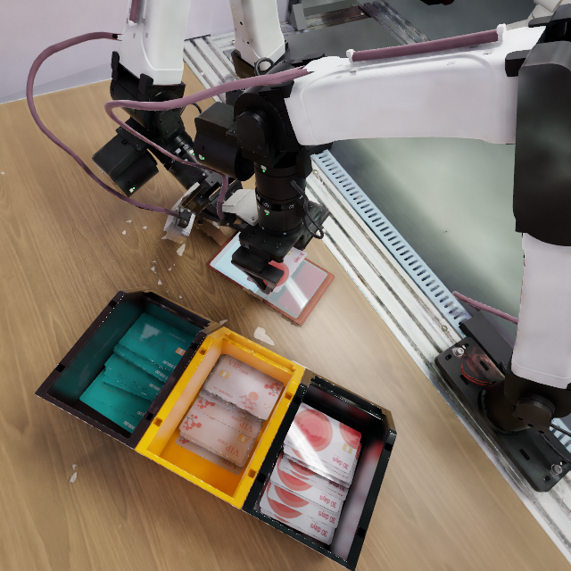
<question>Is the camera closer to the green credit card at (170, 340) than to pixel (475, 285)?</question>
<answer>yes</answer>
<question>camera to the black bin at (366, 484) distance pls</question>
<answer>approximately 0.44 m</answer>
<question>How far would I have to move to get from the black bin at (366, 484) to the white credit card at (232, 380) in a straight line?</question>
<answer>approximately 0.20 m</answer>
